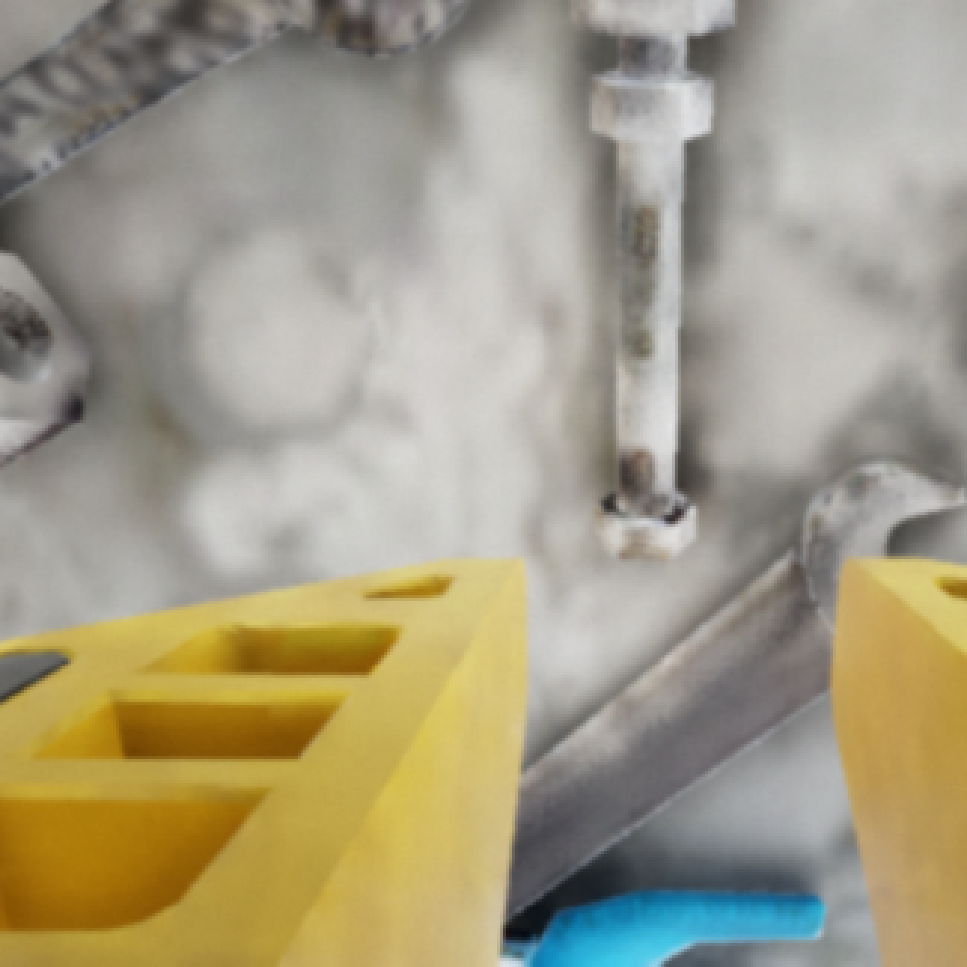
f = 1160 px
Please give the horizontal and the vertical move that line up the jaws with the surface at (x=31, y=421). Answer in a sentence.
Go 6.2 centimetres to the left and 0.2 centimetres up.
Looking at the image, how far left or right of the fingertips is the surface at (x=629, y=876)? Tell me briefly.
Roughly 0.2 centimetres to the left.
Robot, is the grey bolt under 2 centimetres from your finger tips?
no
What's the approach distance from the fingertips to the surface at (x=31, y=421)? Tell me briefly.
Something like 2.9 centimetres.
